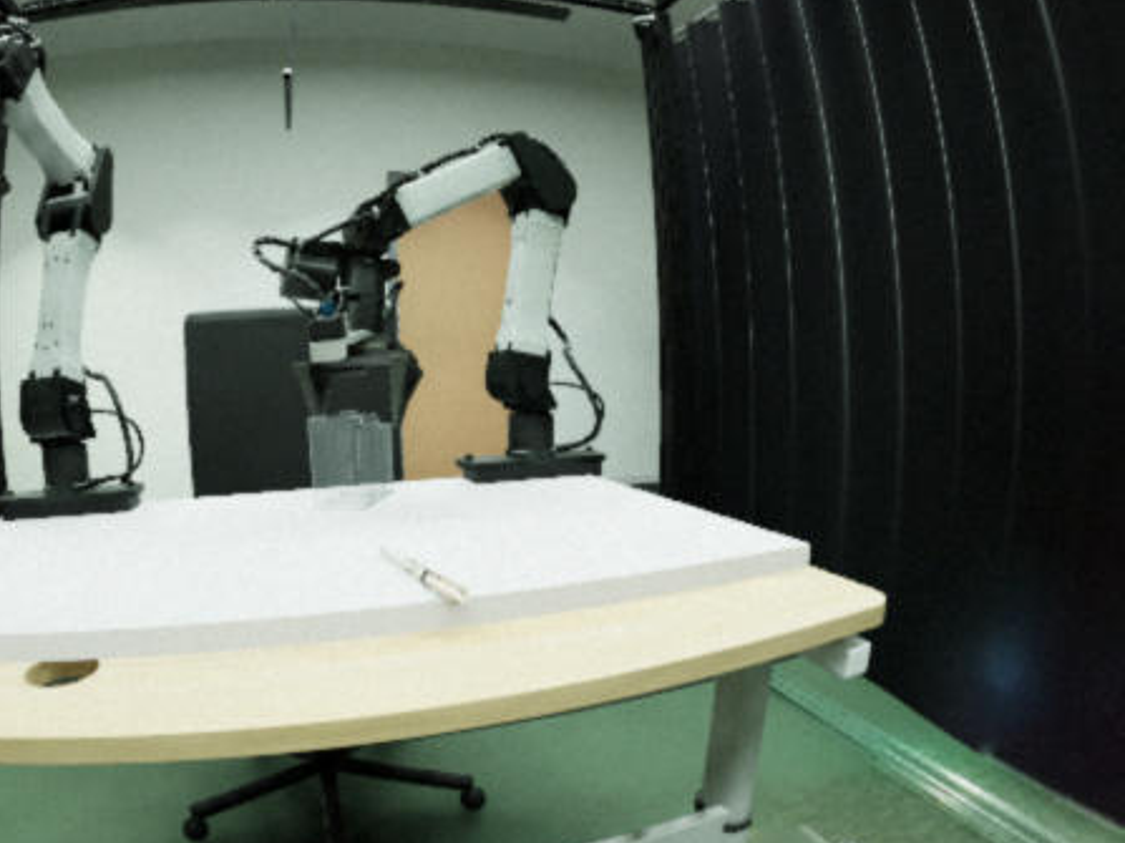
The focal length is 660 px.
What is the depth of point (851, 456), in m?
1.551
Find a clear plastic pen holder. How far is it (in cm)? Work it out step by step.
Position in the image: (361, 454)
Edges: (349, 410), (349, 510)
Size in the image = 510 - 410 = 100 px
Actual size: about 10.7 cm
Depth = focal length * actual size / size in the image = 660 * 10.7 / 100 = 70.6 cm
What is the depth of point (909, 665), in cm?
130.5
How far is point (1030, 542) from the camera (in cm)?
96.3
